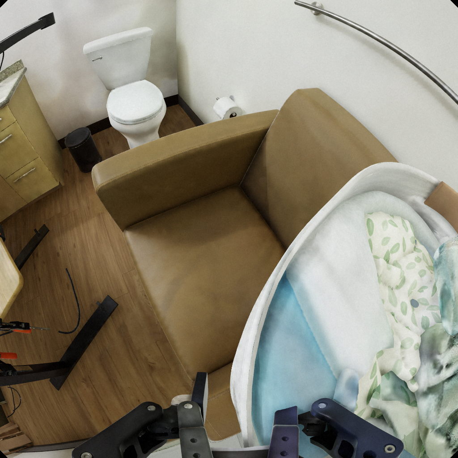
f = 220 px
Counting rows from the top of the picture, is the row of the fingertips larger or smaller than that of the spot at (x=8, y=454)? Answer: The row number is smaller for the fingertips.
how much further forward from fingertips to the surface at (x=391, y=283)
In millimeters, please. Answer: The along-axis distance from the fingertips to the surface at (x=391, y=283) works out to 34 mm.
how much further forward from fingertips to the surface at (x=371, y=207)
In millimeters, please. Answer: The along-axis distance from the fingertips to the surface at (x=371, y=207) works out to 53 mm.
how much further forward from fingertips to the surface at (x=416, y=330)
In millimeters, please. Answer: The along-axis distance from the fingertips to the surface at (x=416, y=330) works out to 13 mm.
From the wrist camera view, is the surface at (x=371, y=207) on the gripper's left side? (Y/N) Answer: N
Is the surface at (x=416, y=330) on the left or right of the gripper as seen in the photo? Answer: Compared with the jaws, the surface at (x=416, y=330) is off to the right.
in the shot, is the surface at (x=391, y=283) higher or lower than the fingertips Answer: In the shot, the surface at (x=391, y=283) appears higher than the fingertips.
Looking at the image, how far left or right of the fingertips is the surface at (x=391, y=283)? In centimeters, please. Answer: Seen from the wrist camera, the surface at (x=391, y=283) is offset from the fingertips by 15.7 cm right.
